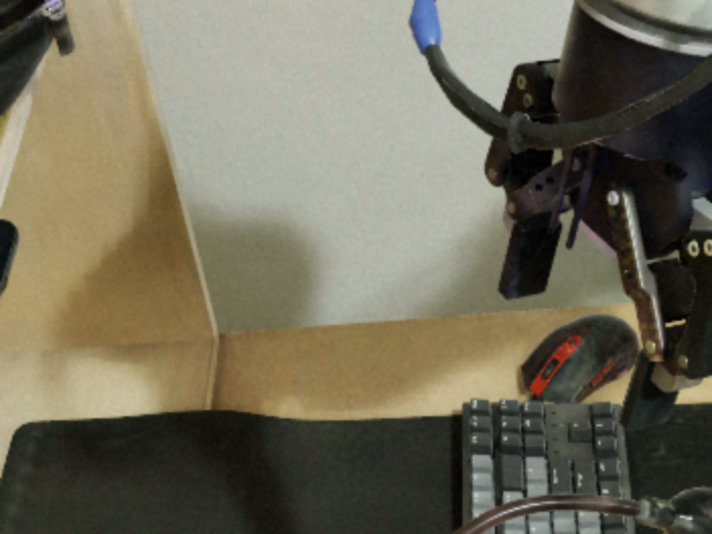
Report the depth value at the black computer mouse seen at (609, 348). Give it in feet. 4.2ft
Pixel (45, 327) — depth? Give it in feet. 4.4ft
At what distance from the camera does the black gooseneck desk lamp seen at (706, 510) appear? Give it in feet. 2.2ft
